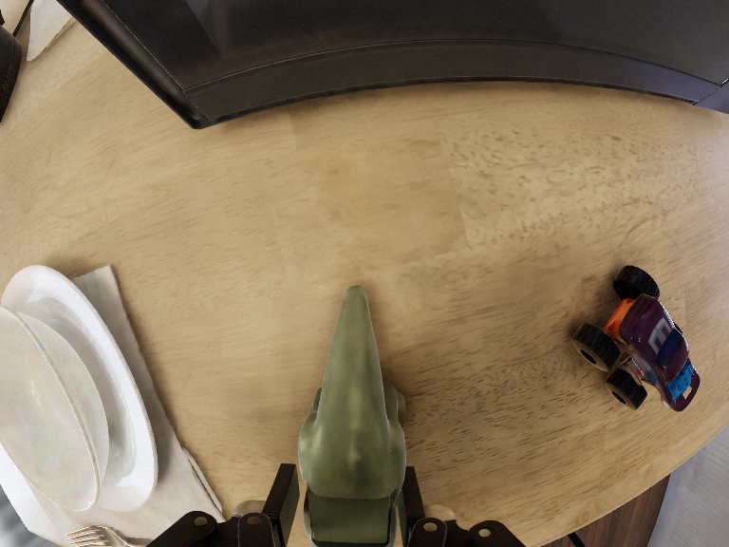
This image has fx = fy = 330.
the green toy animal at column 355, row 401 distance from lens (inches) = 4.4
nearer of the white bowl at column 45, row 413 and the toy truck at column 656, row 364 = toy truck
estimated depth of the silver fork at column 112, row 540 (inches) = 6.4
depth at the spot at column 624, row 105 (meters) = 0.143
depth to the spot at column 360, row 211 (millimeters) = 149
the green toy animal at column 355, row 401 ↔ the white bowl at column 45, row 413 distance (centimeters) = 24.3
